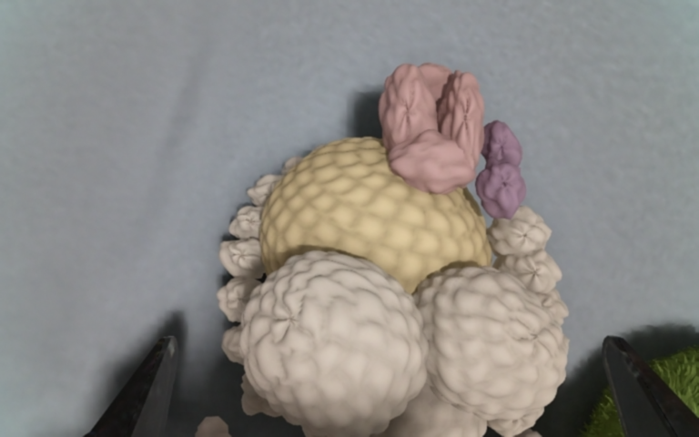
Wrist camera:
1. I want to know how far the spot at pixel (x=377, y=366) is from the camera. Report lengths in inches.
4.0
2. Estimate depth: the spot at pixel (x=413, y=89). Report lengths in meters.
0.126
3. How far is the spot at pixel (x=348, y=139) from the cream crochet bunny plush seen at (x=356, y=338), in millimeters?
54
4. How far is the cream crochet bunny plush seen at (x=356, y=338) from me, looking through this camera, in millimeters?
100
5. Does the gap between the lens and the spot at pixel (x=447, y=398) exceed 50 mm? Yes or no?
yes
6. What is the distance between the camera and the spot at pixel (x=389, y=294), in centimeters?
10.6
